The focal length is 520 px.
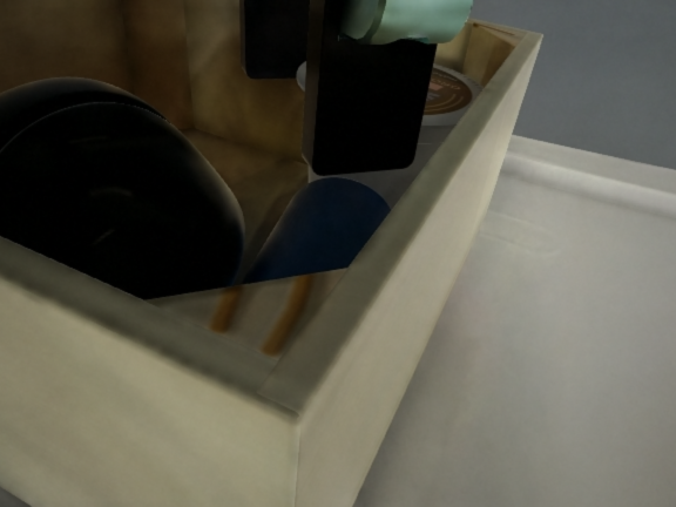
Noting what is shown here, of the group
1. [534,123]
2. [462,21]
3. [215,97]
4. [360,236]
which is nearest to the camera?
[462,21]

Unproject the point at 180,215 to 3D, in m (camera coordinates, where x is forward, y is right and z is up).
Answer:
(0.083, -0.025, 0.006)

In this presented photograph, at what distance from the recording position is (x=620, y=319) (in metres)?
0.132

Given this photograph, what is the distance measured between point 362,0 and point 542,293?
9.5 cm

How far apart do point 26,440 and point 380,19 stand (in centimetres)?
7.5

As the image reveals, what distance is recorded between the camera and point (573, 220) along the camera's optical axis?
6.47 inches

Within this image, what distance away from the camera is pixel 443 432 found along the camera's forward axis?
109 millimetres

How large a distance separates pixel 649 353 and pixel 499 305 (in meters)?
0.037

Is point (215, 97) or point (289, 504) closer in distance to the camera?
point (289, 504)

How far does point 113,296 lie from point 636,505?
0.336ft

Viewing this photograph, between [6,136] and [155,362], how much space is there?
5.8 centimetres

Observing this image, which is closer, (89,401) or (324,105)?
(89,401)

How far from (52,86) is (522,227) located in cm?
13.1

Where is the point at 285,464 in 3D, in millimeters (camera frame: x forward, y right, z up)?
(42, -4, -17)

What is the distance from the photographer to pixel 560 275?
14.5 centimetres

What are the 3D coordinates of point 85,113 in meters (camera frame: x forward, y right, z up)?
(0.083, -0.040, 0.022)

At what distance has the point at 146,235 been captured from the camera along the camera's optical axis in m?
0.080

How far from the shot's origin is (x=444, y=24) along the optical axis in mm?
77

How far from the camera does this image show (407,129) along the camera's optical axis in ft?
0.327

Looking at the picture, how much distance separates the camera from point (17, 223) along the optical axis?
7.6cm

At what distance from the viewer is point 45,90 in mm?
86

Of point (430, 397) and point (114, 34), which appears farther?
point (114, 34)

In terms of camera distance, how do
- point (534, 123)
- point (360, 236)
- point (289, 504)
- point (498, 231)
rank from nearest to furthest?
point (289, 504) → point (360, 236) → point (498, 231) → point (534, 123)
